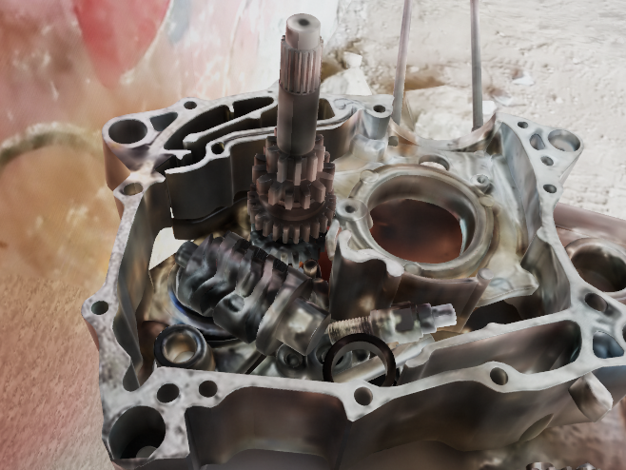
Query: How far does the dark sleeve at (373,344) lie from the point of view of this shot, in inches? Tell me briefly.
Result: Approximately 10.6 inches.
Query: From this vantage point, how far off is the metal shift drum at (246,300), in inches? Tell me briefly.
Result: It's 10.7 inches away.
Query: Give the depth of the surface at (151,215) relative to the camera. Measure in inches. Tell me briefly.
Result: Depth: 12.1 inches.
Query: Does the spark plug at (390,321) lie farther from the camera than the surface at (299,48)? Answer yes or no.
Result: yes
Query: Does the gap between the lens and the gear shaft at (282,169) exceed 4.8 inches? Answer yes or no.
Result: yes
Query: I want to know how far the surface at (439,203) is from the camera. Measure in inches. Tell me briefly.
Result: 14.0 inches, roughly.
Query: Tell me the distance from the camera to the surface at (440,331). Measure in inches. Tell me briefly.
Result: Close to 12.3 inches.
Query: How much distance separates the camera from the surface at (371,377), in inches? Tell me briefly.
Result: Roughly 11.2 inches from the viewpoint.
